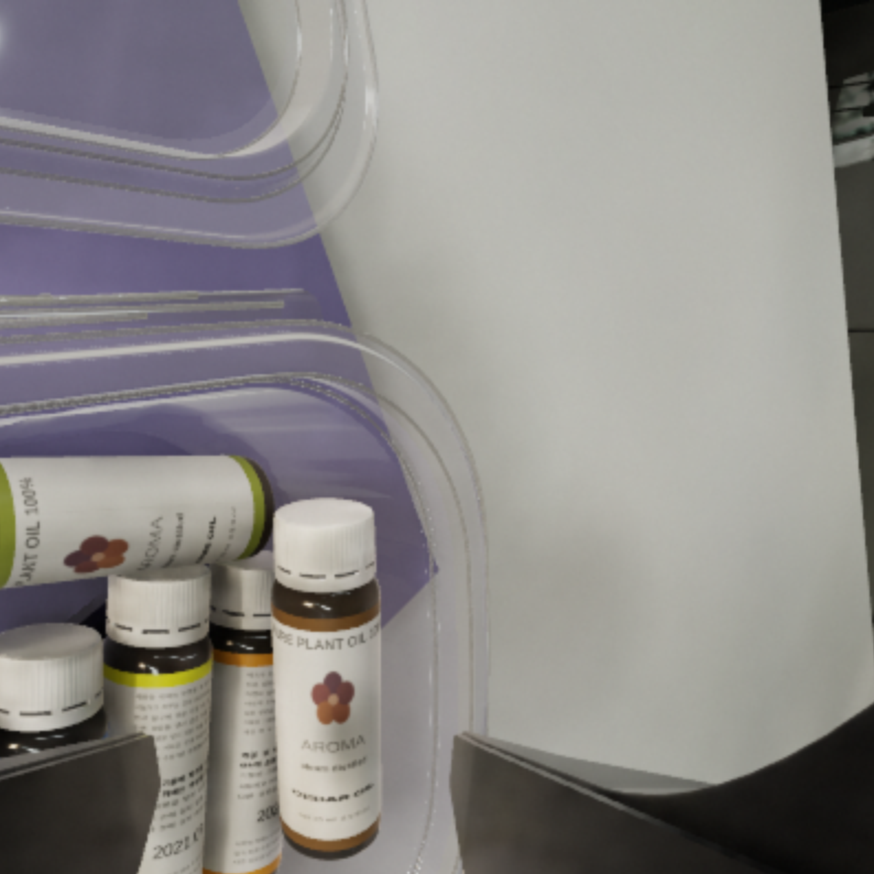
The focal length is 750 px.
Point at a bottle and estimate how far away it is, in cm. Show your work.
Position in the image: (309, 718)
Endpoints: (275, 718), (380, 718)
Apparent span = 380 − 275 = 105 px
Physical span ≈ 2.3 cm
Depth = focal length × physical span ÷ apparent span = 750 × 2.3 ÷ 105 = 16.4 cm
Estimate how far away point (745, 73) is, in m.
0.346
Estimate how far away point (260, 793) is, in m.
0.172
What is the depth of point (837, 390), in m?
0.496
